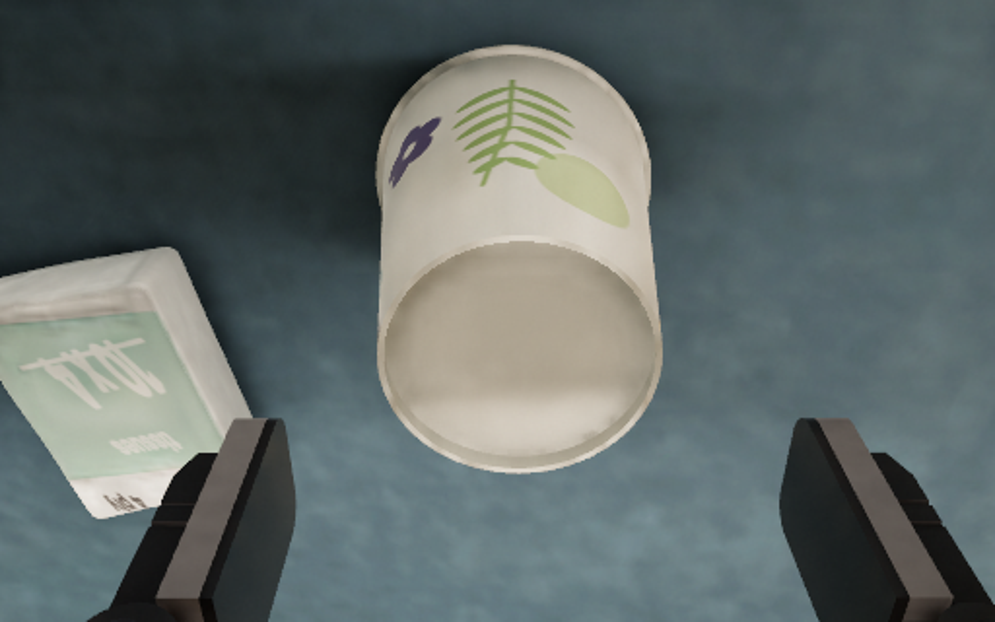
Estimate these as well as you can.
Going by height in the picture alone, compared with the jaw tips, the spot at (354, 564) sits lower.
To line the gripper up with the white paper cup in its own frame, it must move 17 mm up.
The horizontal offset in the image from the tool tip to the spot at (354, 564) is 56 mm to the left.
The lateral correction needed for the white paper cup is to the left.
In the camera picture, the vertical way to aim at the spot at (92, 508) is down.
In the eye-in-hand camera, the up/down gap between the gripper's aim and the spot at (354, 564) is 140 mm down.
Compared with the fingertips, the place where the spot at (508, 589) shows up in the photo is lower.
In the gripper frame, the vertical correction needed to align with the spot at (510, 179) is 30 mm up.
